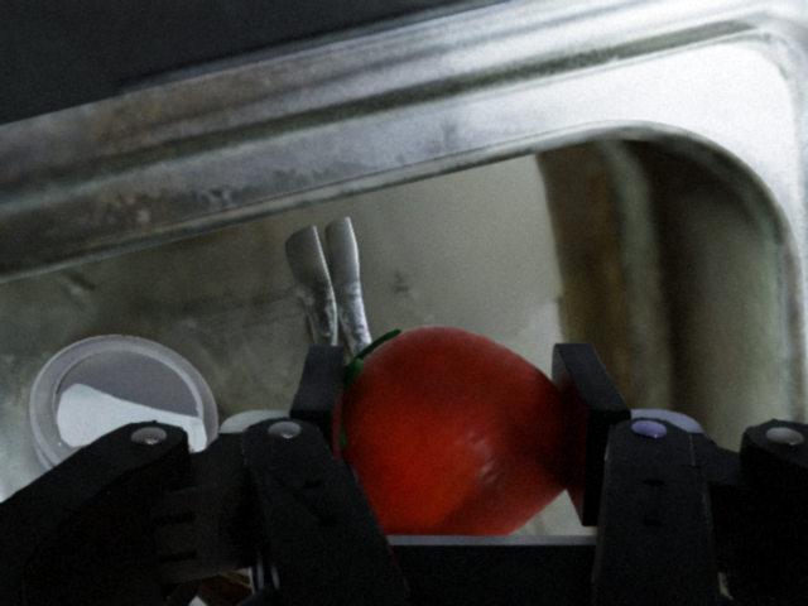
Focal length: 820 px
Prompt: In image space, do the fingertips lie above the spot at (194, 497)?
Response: Yes.

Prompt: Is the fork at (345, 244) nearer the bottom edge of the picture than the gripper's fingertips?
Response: No.

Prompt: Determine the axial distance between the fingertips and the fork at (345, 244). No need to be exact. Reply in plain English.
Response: Roughly 8 inches ahead of the tips.

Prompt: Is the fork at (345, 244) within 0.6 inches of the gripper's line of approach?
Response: No.

